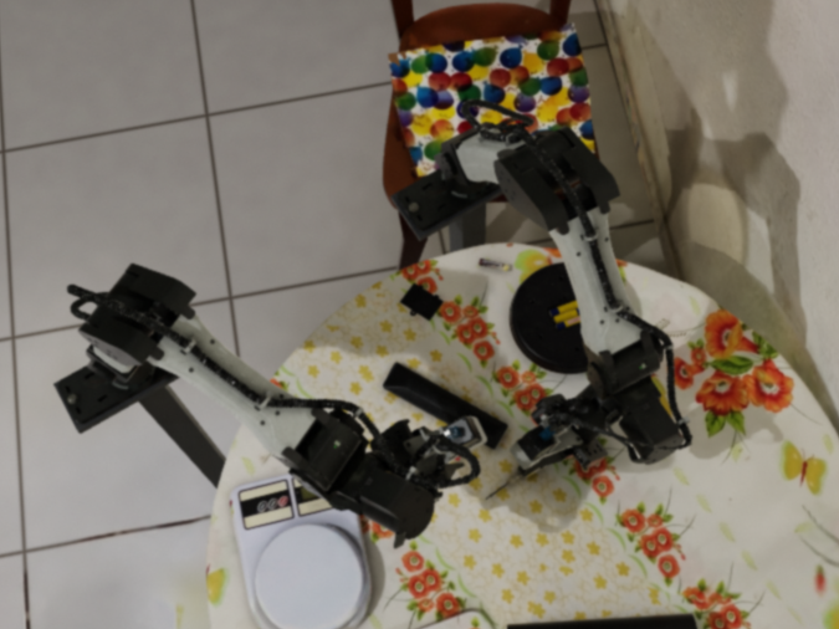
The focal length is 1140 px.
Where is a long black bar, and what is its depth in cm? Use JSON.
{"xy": [456, 407], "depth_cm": 151.8}
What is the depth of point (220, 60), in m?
2.573
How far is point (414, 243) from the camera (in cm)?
207.9
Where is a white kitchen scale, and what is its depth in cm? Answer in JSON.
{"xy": [320, 569], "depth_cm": 143.1}
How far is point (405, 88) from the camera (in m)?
2.029
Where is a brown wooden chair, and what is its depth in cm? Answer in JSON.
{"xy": [485, 21], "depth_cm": 208.7}
